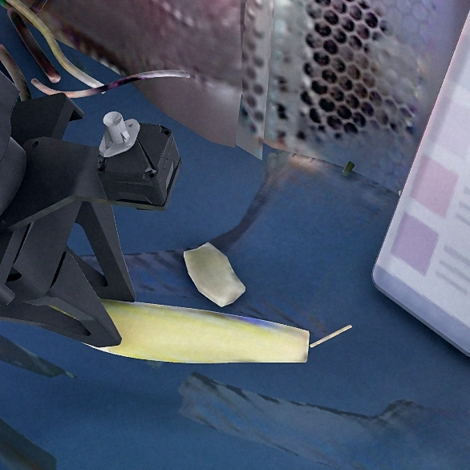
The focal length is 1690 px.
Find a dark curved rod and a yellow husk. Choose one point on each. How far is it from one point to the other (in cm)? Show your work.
Dark curved rod: at (25, 91), depth ≈ 99.9 cm
Yellow husk: at (246, 340), depth ≈ 76.7 cm
Gap across the image ≈ 19.0 cm
Depth gap = 99.9 - 76.7 = 23.2 cm
Straight-line distance = √(gap across the image² + depth gap²) = √(19.0² + 23.2²) = 30.0 cm
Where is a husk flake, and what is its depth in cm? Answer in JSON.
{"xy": [212, 280], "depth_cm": 87.5}
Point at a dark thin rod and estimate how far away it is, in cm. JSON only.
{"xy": [17, 20], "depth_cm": 106.0}
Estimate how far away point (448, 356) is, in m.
0.842
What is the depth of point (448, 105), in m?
0.828
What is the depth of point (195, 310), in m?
0.779
